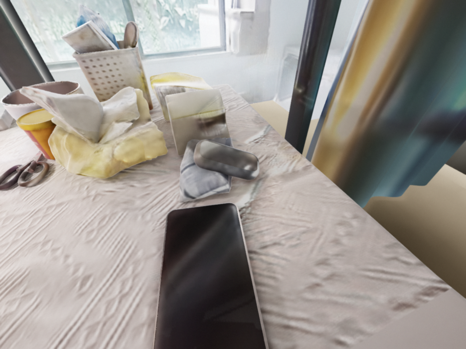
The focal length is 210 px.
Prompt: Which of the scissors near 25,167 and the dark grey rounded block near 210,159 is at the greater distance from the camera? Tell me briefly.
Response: I think the scissors.

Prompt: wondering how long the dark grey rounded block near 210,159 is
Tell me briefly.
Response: Around 0.084 m, longest side.

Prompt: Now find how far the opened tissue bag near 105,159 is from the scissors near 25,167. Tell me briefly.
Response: The distance is about 0.146 m.

